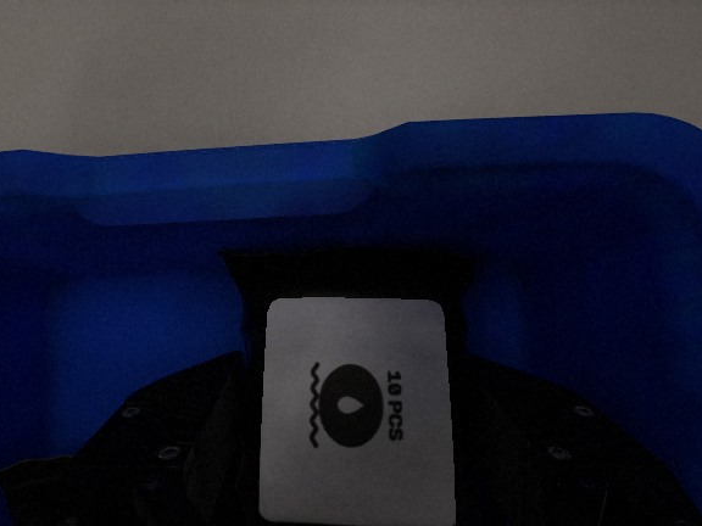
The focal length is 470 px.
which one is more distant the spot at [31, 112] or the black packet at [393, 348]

spot at [31, 112]

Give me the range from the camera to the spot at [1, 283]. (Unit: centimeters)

16.0

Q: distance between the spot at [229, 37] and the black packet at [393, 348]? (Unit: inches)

5.6

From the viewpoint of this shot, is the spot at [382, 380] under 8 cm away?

no

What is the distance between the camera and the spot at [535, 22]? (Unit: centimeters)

18.6

